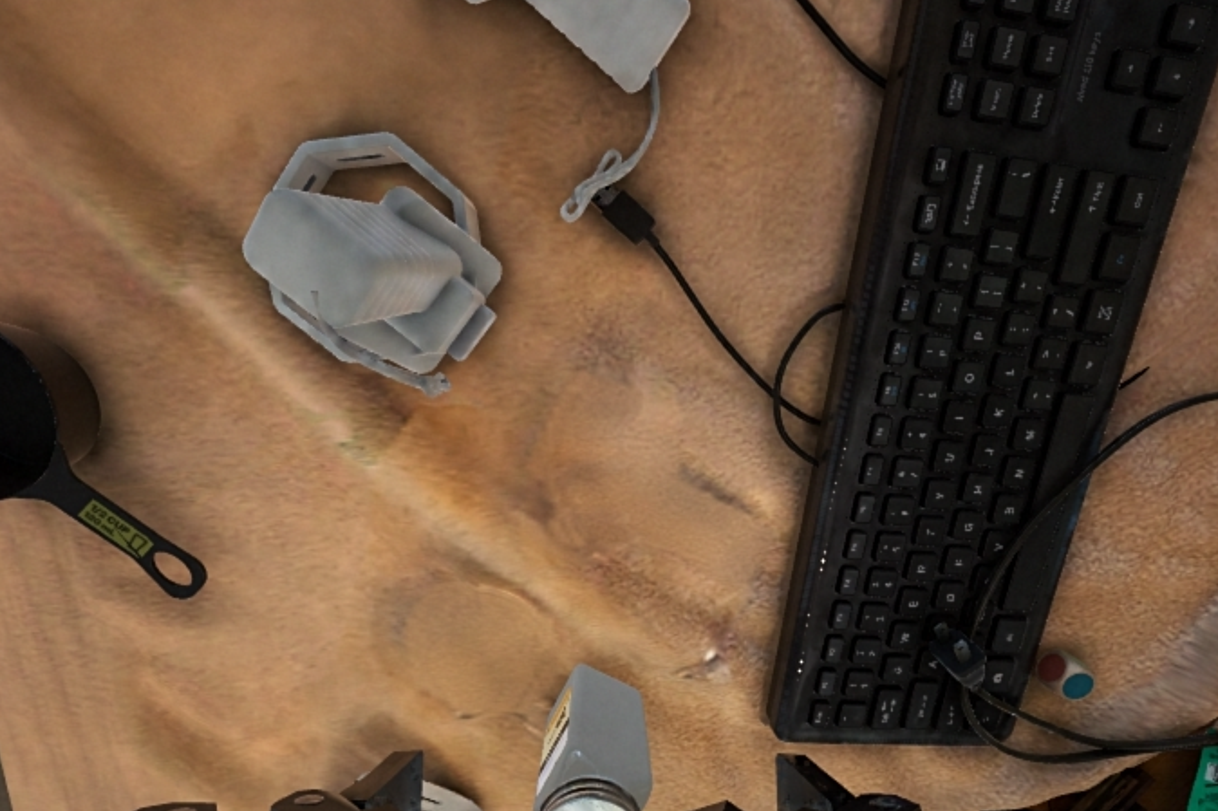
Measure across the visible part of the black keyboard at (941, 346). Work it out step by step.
True span: about 14.2 cm
Edges: (838, 326), (1121, 381)
Span in the image = sqrt((1121 - 838)^2 + (381 - 326)^2) = 288 px
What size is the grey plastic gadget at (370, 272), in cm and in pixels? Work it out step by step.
True span: about 9.0 cm
Edges: (323, 344), (438, 171)
Span in the image = sqrt((438 - 323)^2 + (344 - 171)^2) = 208 px
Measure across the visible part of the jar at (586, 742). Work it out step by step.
True span: about 5.4 cm
Edges: (543, 742), (648, 742)
Span in the image = 648 - 543 = 105 px
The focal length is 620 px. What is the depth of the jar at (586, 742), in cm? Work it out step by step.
Depth = focal length * true span / span in the image = 620 * 5.4 / 105 = 31.9 cm
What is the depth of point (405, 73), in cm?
27.8
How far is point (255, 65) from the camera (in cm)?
27.5
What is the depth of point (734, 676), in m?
0.337
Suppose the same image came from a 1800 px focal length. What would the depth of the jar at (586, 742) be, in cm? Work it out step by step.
Depth = focal length * true span / span in the image = 1800 * 5.4 / 105 = 92.6 cm
